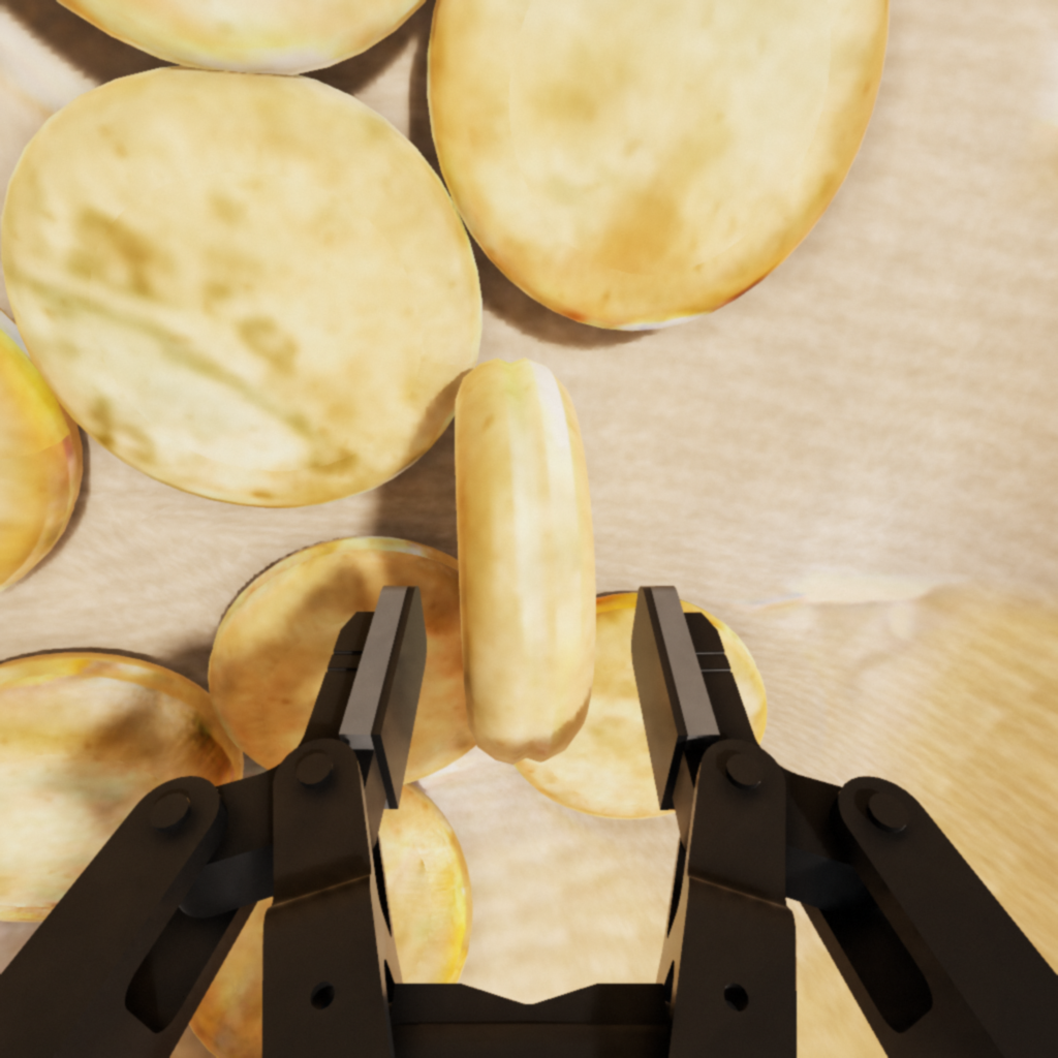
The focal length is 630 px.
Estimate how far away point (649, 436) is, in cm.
19.5
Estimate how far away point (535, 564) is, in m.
0.111
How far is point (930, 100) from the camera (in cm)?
14.4
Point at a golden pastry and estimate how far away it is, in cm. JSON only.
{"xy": [502, 613], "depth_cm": 11.0}
